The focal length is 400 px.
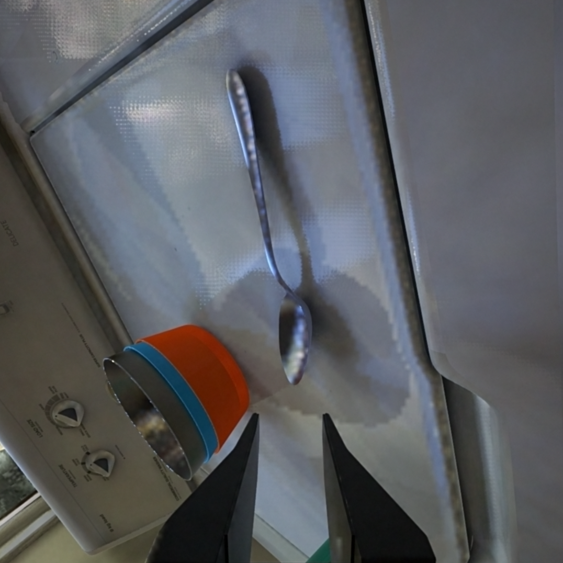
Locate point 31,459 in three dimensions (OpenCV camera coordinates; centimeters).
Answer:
(-34.7, 24.8, 55.9)

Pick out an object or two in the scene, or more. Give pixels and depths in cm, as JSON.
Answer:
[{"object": "orange bowl", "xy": [210, 378], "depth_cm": 31.1}, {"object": "grey bowl", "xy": [167, 439], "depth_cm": 37.8}, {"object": "small washer knob", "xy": [105, 464], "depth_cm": 57.9}, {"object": "metal spoon", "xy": [300, 342], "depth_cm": 23.5}, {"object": "blue bowl", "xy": [195, 412], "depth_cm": 29.6}]

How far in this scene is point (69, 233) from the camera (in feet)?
1.60

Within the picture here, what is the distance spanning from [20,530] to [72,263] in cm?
63.3

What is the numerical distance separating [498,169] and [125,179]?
278mm

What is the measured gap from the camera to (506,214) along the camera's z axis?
4.98 inches

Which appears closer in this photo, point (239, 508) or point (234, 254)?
point (239, 508)

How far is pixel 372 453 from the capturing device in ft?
0.83

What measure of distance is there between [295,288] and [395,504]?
127mm

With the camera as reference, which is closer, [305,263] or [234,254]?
[305,263]

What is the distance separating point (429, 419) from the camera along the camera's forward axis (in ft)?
0.65

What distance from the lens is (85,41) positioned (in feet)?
0.85

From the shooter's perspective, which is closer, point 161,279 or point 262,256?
point 262,256

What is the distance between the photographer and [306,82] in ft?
0.52

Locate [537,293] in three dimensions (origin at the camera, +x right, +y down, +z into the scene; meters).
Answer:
(0.086, 0.004, 0.131)

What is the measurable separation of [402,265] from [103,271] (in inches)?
16.16

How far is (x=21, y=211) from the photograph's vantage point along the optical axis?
1.531 feet

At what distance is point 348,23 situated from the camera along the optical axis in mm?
135
